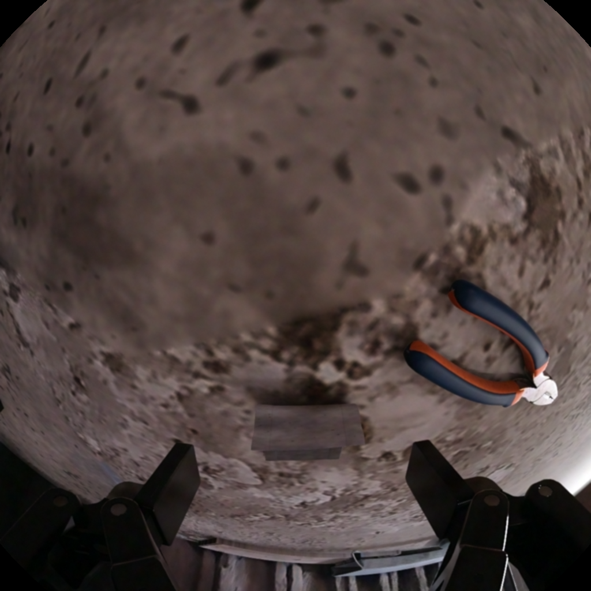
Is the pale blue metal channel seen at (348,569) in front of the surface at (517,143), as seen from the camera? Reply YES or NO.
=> NO
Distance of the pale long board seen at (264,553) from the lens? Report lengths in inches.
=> 12.1
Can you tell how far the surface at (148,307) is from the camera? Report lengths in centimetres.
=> 12.0
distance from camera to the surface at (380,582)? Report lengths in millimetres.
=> 359
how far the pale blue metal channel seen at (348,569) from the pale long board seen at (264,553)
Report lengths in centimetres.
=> 26.0
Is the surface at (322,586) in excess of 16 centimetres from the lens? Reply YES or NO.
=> YES
